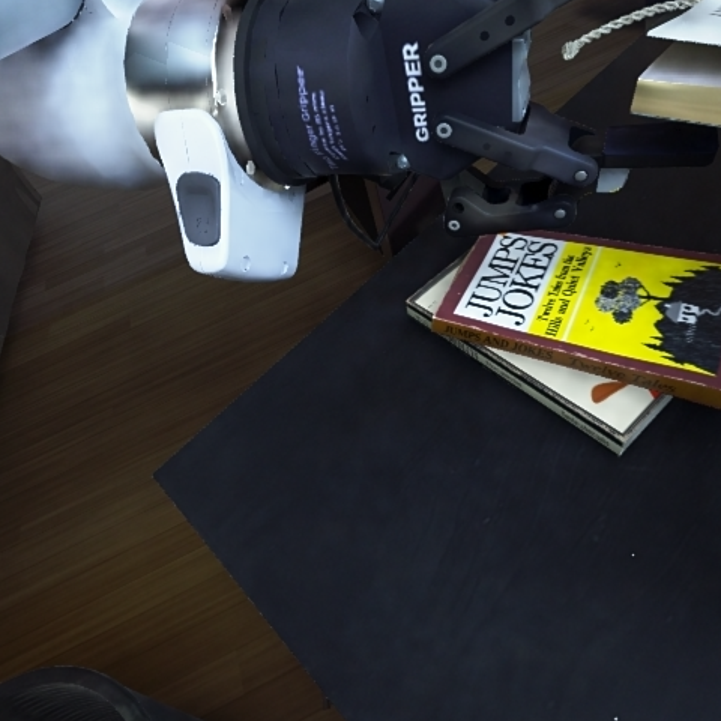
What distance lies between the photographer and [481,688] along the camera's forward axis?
23.4 cm

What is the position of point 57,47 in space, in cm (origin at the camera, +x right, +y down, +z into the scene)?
(-13.6, -14.0, 21.8)

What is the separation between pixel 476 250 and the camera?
0.37 meters

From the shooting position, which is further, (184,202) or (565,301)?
(565,301)

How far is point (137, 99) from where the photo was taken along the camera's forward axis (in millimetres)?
206

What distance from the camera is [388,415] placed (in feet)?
1.11

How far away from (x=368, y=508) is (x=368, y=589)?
0.05 metres

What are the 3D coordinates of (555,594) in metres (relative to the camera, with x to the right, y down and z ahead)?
(0.098, 0.118, 0.251)

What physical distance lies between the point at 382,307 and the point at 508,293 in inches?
4.24

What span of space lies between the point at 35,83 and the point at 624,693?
0.38 meters

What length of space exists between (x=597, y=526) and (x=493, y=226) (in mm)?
169

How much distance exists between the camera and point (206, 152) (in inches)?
7.94

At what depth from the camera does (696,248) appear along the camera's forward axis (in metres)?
0.37

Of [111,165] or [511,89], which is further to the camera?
[111,165]

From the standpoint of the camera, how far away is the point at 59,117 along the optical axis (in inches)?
8.97

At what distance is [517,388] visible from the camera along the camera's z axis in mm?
327

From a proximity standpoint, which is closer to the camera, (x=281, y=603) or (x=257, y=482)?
(x=281, y=603)
